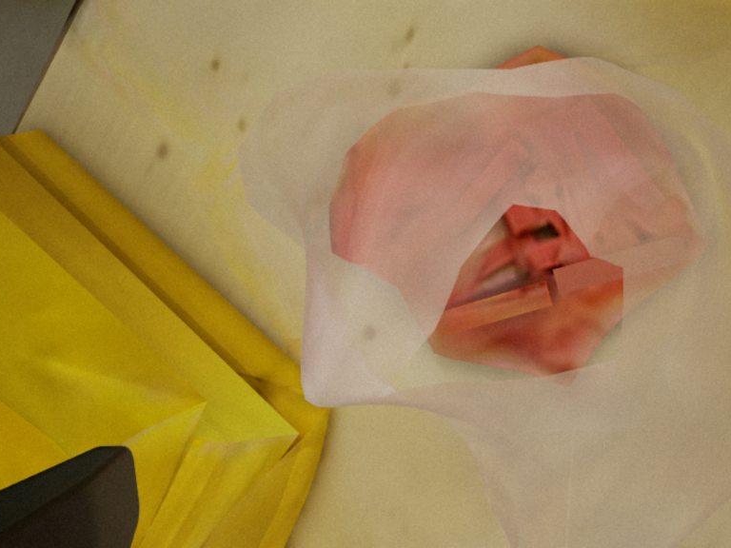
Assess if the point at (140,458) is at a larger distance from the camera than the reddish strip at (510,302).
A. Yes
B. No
B
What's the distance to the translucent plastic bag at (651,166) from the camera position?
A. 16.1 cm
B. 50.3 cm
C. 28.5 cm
C
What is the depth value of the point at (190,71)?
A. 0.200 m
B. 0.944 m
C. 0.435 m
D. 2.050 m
C
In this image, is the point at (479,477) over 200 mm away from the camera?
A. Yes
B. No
A
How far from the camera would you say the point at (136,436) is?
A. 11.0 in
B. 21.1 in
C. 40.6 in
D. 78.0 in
A
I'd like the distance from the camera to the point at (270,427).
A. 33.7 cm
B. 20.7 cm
A
